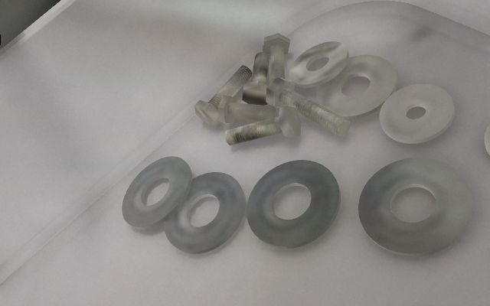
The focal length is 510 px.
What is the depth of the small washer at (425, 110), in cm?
14.1
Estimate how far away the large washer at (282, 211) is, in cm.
15.1
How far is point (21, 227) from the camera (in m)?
0.18
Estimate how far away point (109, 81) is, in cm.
17.5
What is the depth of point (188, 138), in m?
0.19
